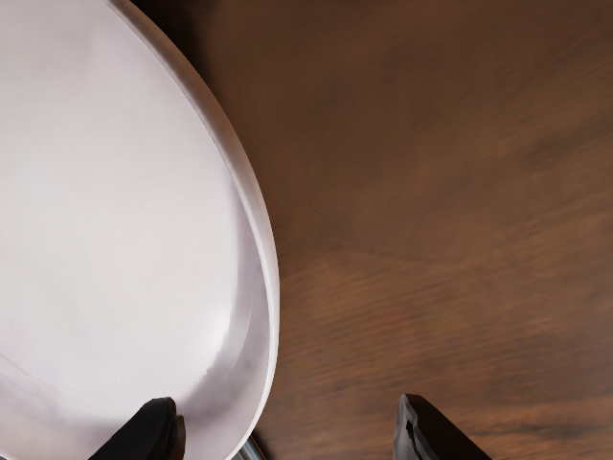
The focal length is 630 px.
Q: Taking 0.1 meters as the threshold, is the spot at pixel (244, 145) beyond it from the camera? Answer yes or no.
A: yes
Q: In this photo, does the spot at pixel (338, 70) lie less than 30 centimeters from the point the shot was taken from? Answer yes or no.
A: yes
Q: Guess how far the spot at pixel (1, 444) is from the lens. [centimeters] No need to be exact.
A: 24 centimeters
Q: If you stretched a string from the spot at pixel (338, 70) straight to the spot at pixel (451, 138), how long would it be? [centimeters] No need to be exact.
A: 4 centimeters
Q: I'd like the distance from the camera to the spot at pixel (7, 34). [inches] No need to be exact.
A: 7 inches
